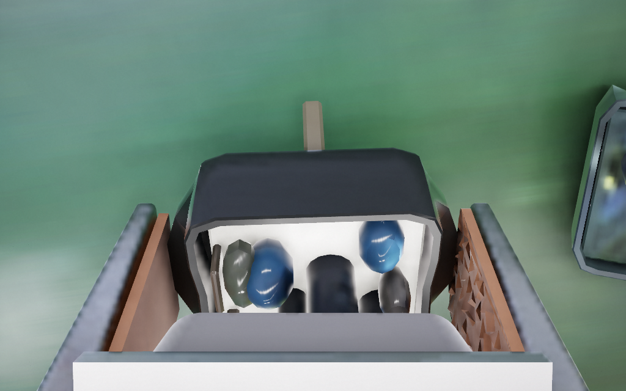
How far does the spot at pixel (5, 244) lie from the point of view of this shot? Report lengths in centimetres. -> about 19.4 cm
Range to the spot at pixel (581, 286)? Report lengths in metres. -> about 0.205 m
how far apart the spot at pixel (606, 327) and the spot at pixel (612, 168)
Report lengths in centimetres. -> about 5.8 cm
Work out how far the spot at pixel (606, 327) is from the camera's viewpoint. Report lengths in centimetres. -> about 21.0 cm
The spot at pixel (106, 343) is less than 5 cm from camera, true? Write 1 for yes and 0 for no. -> 0
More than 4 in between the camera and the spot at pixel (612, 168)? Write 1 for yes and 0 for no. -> 1
